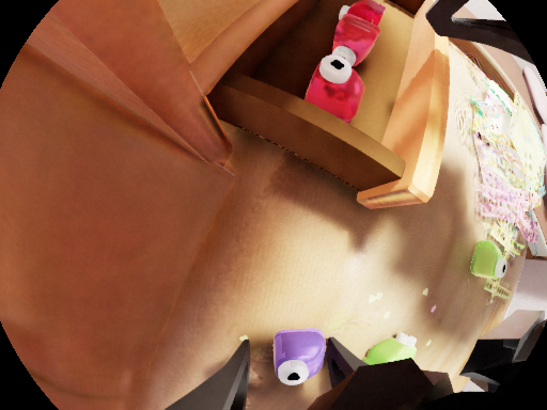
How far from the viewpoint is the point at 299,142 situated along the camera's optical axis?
0.091 metres

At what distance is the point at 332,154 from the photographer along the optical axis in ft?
0.276

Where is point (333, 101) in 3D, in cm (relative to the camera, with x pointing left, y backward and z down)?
(-3.1, -9.2, -5.2)

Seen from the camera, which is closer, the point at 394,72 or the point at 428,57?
the point at 428,57

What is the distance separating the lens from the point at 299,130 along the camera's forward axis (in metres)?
0.079

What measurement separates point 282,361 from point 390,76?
196 millimetres

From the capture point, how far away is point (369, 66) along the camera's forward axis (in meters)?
0.113

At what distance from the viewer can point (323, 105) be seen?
0.098 meters

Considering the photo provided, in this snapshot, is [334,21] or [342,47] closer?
[342,47]

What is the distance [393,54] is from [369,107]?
0.071m

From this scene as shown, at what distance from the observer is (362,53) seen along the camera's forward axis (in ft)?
0.312

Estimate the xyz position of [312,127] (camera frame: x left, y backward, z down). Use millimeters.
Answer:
(-14, -72, -29)

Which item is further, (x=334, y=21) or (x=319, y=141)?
(x=334, y=21)

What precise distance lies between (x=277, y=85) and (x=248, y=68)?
0.068ft

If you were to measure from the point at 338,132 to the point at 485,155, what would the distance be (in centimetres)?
18.7

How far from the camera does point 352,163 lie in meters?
0.082

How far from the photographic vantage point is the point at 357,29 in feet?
0.277
